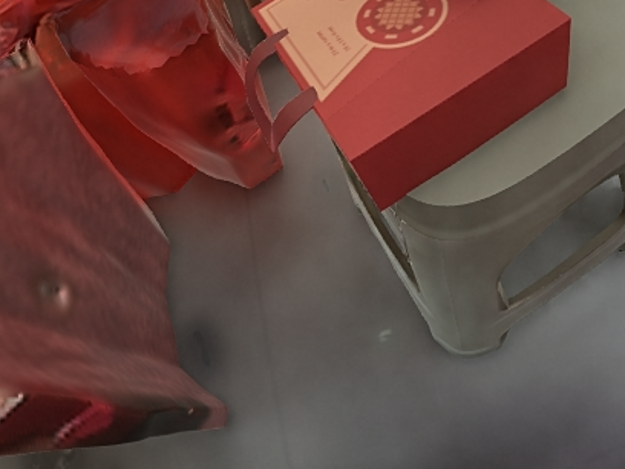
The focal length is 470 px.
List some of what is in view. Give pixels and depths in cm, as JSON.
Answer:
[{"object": "red gift box", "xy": [409, 62], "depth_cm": 22.4}]

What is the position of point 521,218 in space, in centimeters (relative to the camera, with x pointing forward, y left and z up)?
(26.6, -12.8, 0.7)

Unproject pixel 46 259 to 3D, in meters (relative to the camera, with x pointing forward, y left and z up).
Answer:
(0.377, 0.240, -0.031)

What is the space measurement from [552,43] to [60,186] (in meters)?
0.454

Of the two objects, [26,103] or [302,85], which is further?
[26,103]

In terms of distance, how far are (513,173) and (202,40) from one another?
305 millimetres

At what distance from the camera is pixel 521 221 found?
0.269m

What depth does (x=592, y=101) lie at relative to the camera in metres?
0.236

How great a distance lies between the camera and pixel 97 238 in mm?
500

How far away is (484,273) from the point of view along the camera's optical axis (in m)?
0.315

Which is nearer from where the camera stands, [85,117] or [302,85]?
[302,85]

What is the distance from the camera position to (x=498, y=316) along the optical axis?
0.392m

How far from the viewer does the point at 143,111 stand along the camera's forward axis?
450mm

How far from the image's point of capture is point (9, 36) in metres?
0.375

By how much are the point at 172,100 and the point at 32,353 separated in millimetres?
269

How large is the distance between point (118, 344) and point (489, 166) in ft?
1.315

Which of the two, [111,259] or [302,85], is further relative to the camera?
[111,259]

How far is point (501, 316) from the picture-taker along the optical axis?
394mm
